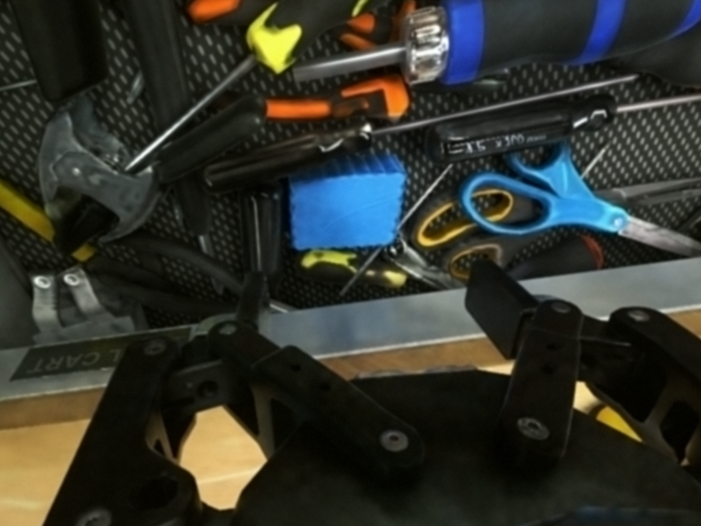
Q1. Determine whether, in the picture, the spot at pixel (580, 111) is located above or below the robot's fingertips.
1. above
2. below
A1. 1.

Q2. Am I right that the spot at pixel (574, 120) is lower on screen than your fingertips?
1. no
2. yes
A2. 1.

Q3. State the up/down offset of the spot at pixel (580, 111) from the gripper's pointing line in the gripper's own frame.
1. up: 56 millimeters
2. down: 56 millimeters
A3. 1.

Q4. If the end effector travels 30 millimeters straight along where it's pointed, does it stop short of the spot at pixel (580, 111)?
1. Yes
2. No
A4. 1.

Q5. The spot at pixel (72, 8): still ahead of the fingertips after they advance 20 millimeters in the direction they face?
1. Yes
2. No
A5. 1.

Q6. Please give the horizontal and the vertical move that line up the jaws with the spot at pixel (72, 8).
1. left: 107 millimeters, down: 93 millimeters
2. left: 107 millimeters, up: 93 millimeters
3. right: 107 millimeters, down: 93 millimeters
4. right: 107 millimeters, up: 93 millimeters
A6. 2.

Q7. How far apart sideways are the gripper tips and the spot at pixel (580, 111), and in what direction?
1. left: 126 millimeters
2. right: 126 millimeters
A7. 2.

